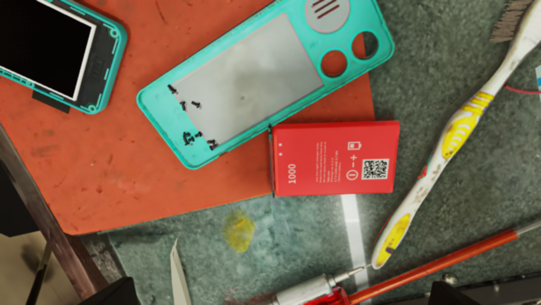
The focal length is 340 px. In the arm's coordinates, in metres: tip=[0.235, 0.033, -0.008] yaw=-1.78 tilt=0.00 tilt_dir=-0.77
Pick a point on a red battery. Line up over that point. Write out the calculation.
Red battery: at (347, 148)
Where the gripper would land: (280, 172)
Error right in the picture ~ 0.036 m
Error up in the picture ~ 0.015 m
Picture right, in the arm's axes = (cos(yaw), sin(yaw)) = (cos(-1.78), sin(-1.78)) = (-0.208, -0.978)
Picture up, in the arm's axes = (-sin(yaw), cos(yaw)) = (0.978, -0.208)
Move = error right * picture right + error up * picture up = 0.036 * (-0.208, -0.978) + 0.015 * (0.978, -0.208) = (0.007, -0.038) m
New position = tip + move = (0.235, 0.033) + (0.007, -0.038) = (0.242, -0.005) m
Length of the move = sqrt(0.007**2 + (-0.038)**2) = 0.039 m
Lined up to begin with (within 0.02 m)? 0.039 >= 0.02, so no
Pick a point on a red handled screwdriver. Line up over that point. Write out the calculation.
Red handled screwdriver: at (399, 279)
Where the gripper would land: (280, 172)
Error right in the picture ~ 0.075 m
Error up in the picture ~ -0.076 m
Picture right, in the arm's axes = (cos(yaw), sin(yaw)) = (cos(-1.78), sin(-1.78)) = (-0.208, -0.978)
Picture up, in the arm's axes = (-sin(yaw), cos(yaw)) = (0.978, -0.208)
Move = error right * picture right + error up * picture up = 0.075 * (-0.208, -0.978) + (-0.076) * (0.978, -0.208) = (-0.090, -0.058) m
New position = tip + move = (0.235, 0.033) + (-0.090, -0.058) = (0.145, -0.025) m
Length of the move = sqrt((-0.090)**2 + (-0.058)**2) = 0.107 m
Lined up to begin with (within 0.02 m)? 0.107 >= 0.02, so no
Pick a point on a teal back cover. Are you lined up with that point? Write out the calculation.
Teal back cover: at (267, 84)
Where the gripper would land: (280, 172)
Error right in the picture ~ -0.007 m
Error up in the picture ~ 0.049 m
Picture right, in the arm's axes = (cos(yaw), sin(yaw)) = (cos(-1.78), sin(-1.78)) = (-0.208, -0.978)
Picture up, in the arm's axes = (-sin(yaw), cos(yaw)) = (0.978, -0.208)
Move = error right * picture right + error up * picture up = -0.007 * (-0.208, -0.978) + 0.049 * (0.978, -0.208) = (0.049, -0.003) m
New position = tip + move = (0.235, 0.033) + (0.049, -0.003) = (0.284, 0.030) m
Length of the move = sqrt(0.049**2 + (-0.003)**2) = 0.049 m
Lined up (within 0.02 m)? 0.049 >= 0.02, so no
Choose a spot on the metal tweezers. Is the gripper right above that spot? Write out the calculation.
Metal tweezers: at (179, 285)
Where the gripper would land: (280, 172)
Error right in the picture ~ -0.066 m
Error up in the picture ~ -0.083 m
Picture right, in the arm's axes = (cos(yaw), sin(yaw)) = (cos(-1.78), sin(-1.78)) = (-0.208, -0.978)
Picture up, in the arm's axes = (-sin(yaw), cos(yaw)) = (0.978, -0.208)
Move = error right * picture right + error up * picture up = -0.066 * (-0.208, -0.978) + (-0.083) * (0.978, -0.208) = (-0.067, 0.082) m
New position = tip + move = (0.235, 0.033) + (-0.067, 0.082) = (0.168, 0.115) m
Length of the move = sqrt((-0.067)**2 + 0.082**2) = 0.106 m
Lined up (within 0.02 m)? 0.106 >= 0.02, so no
